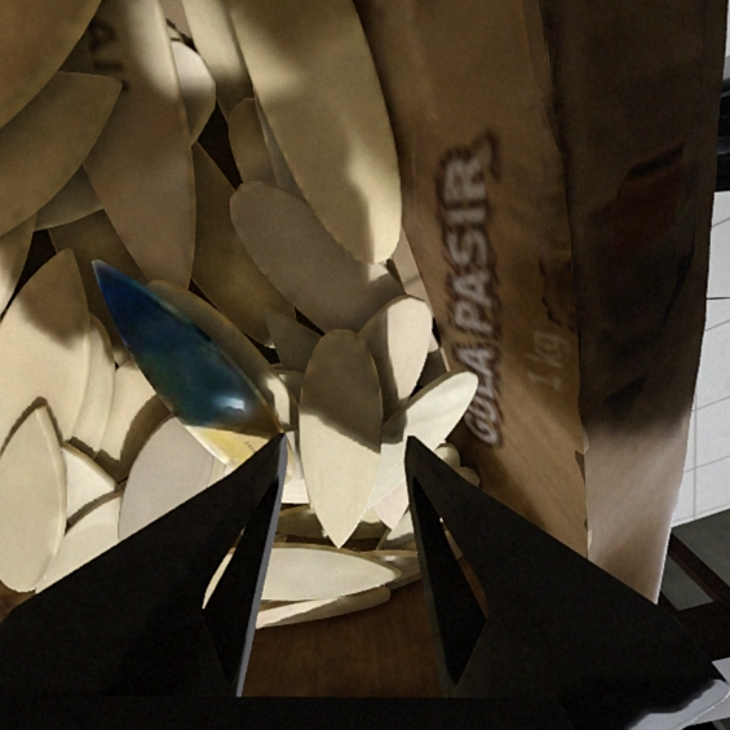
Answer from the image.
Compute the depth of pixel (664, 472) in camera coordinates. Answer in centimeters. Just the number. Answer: 13.8
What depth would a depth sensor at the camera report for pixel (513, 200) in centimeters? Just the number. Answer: 7.4
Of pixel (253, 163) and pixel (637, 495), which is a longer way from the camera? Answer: pixel (637, 495)
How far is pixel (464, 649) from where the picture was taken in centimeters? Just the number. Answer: 7.7
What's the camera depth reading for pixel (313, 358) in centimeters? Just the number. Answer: 9.6
